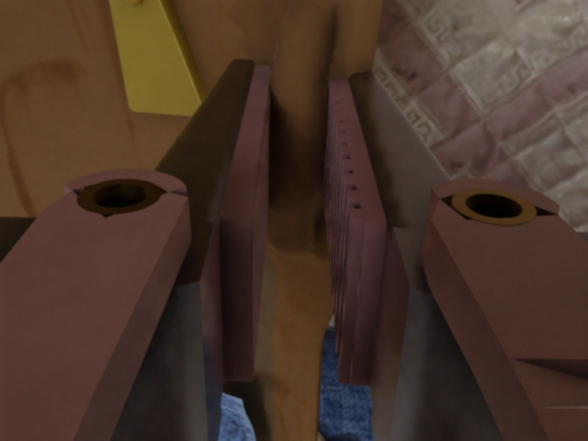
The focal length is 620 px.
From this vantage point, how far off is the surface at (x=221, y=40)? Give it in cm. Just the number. 12.8
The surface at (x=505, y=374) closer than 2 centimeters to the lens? No.
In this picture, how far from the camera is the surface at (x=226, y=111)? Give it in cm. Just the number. 8.0
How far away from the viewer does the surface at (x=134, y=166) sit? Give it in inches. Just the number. 6.9
